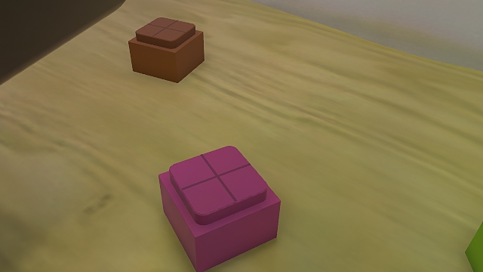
Q1. Find the real distance, not the image one, between the brown square brick at [169, 43] and the pink square brick at [207, 201]. (in inches) Number only.
A1. 4.8

Q2. How far is the pink square brick at [207, 201] from me, looking through this camera in inches? Number only.
A2. 5.0

Q3. I need the width of the brown square brick at [169, 43]. (in inches) Number only.
A3. 1.8

